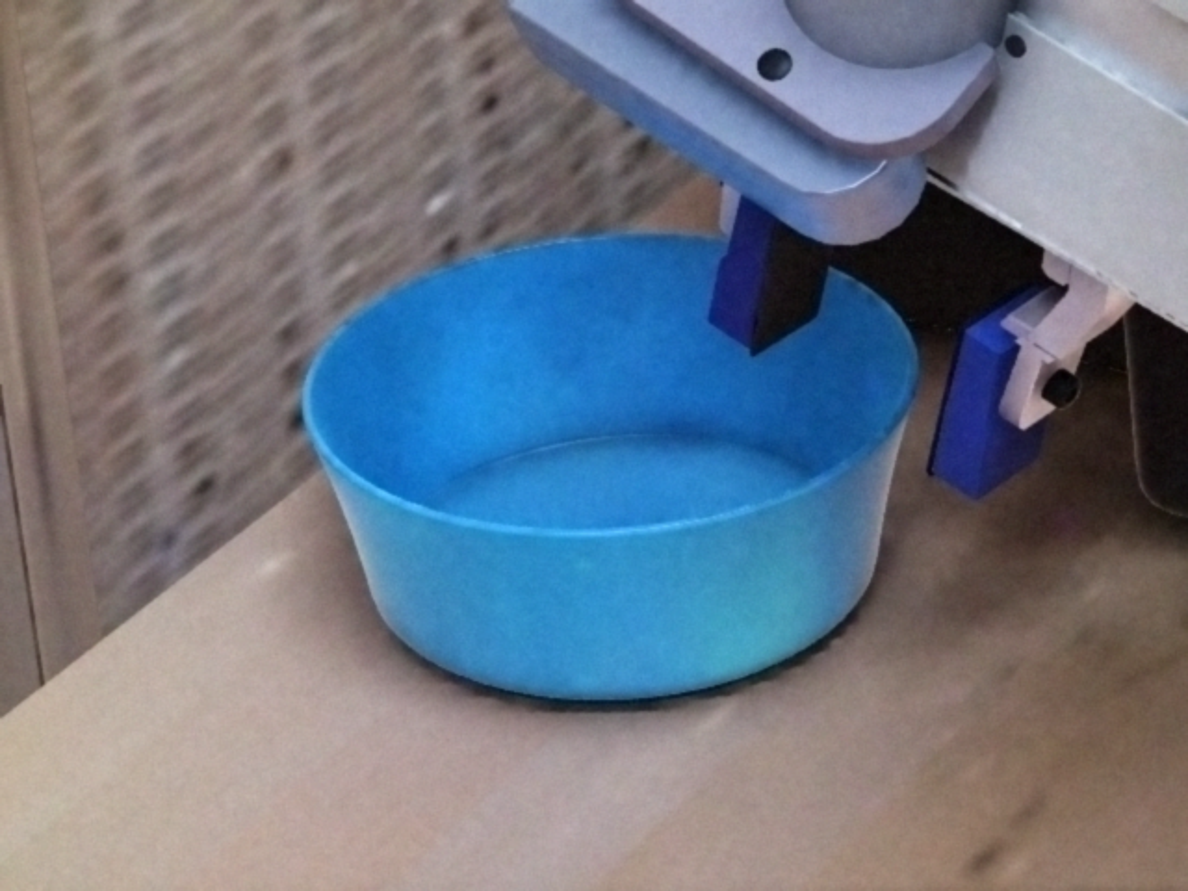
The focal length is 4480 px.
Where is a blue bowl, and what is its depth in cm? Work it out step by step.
Position in the image: (518, 424)
Opposite edges: (325, 468), (892, 468)
Size in pixels = 892 - 325 = 567 px
Actual size: about 10.6 cm
Depth = focal length * actual size / size in pixels = 4480 * 10.6 / 567 = 83.8 cm
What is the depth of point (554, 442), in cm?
92.0
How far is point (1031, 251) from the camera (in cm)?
93.1
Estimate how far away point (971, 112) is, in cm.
74.5
